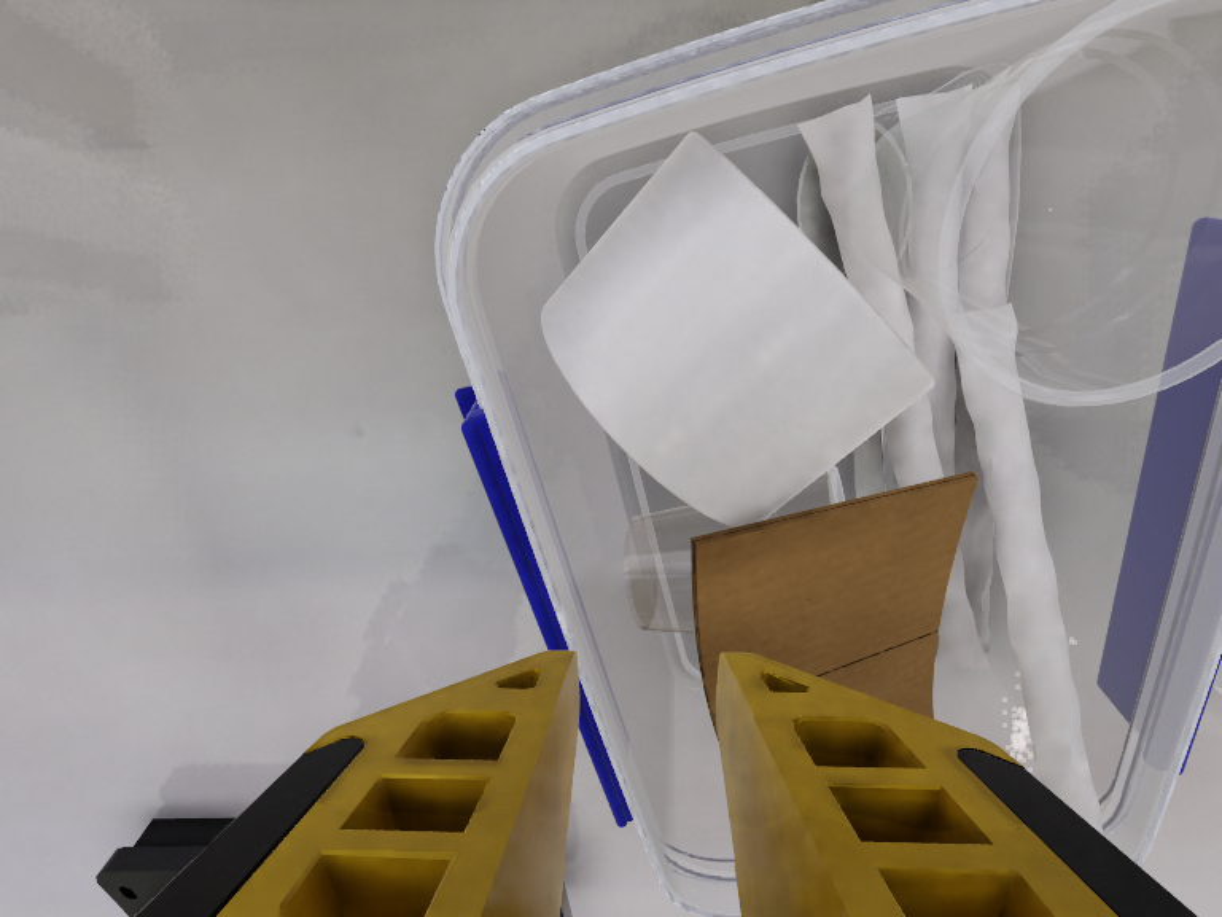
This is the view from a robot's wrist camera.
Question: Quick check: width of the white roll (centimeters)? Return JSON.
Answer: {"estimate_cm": 5.7}

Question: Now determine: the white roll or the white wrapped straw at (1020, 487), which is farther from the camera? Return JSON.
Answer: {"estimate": "white wrapped straw"}

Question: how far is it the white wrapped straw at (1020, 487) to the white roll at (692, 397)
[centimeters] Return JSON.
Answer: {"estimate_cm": 8.8}

